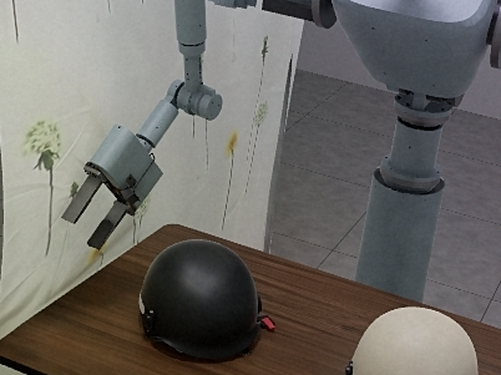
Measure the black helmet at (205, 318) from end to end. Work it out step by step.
Real span ≈ 22.3 cm
Edge pixels: (170, 246), (224, 357)
Span in pixels = √((224 - 170)² + (357 - 246)²) = 123 px
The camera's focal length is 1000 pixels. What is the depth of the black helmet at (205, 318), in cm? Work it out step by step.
Distance = focal length × real span / span in pixels = 1000 × 22.3 / 123 = 181.3 cm
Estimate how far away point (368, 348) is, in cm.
164.4
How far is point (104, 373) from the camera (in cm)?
168.4
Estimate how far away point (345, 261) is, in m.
3.632
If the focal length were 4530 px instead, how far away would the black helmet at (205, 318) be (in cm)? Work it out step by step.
Distance = focal length × real span / span in pixels = 4530 × 22.3 / 123 = 821.3 cm
